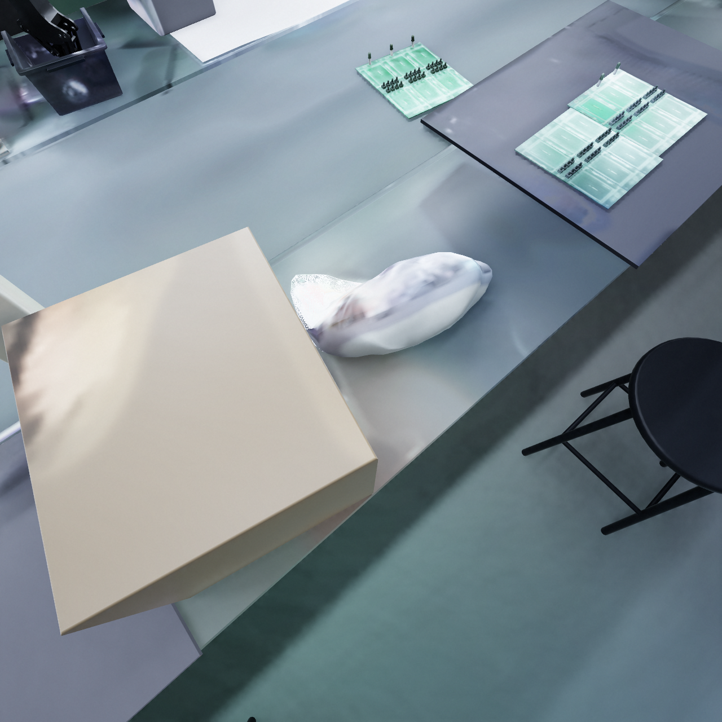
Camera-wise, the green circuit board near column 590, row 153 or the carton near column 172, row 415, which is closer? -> the carton
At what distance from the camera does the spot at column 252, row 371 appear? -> around 268 mm
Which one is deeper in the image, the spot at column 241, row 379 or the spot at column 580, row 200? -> the spot at column 580, row 200
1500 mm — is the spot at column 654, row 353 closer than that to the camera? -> yes
